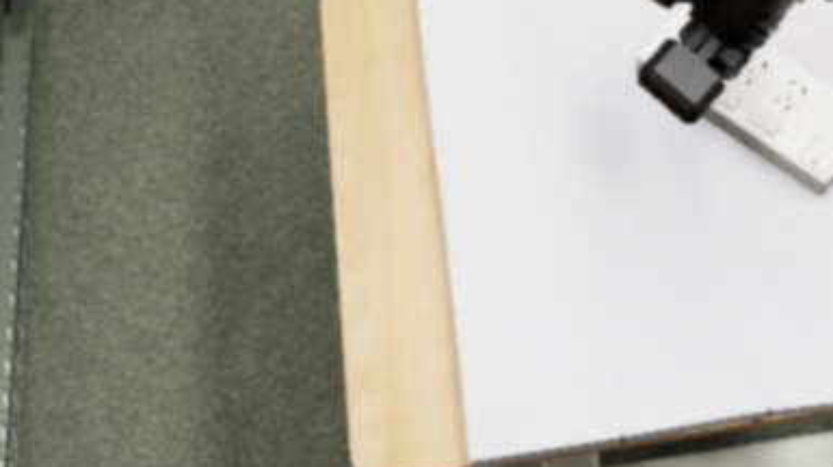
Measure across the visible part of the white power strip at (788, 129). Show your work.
Actual size: about 9.2 cm
Edge pixels: (768, 161), (822, 80)
Size in the image = sqrt((822 - 768)^2 + (161 - 80)^2) = 97 px
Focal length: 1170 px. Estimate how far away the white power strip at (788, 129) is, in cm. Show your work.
Distance from the camera = focal length * actual size / size in the image = 1170 * 9.2 / 97 = 111.0 cm
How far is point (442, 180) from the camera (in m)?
1.073
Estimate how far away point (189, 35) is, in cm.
197.8
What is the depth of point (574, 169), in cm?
107.2
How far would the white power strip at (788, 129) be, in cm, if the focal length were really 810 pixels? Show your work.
Distance from the camera = focal length * actual size / size in the image = 810 * 9.2 / 97 = 76.8 cm
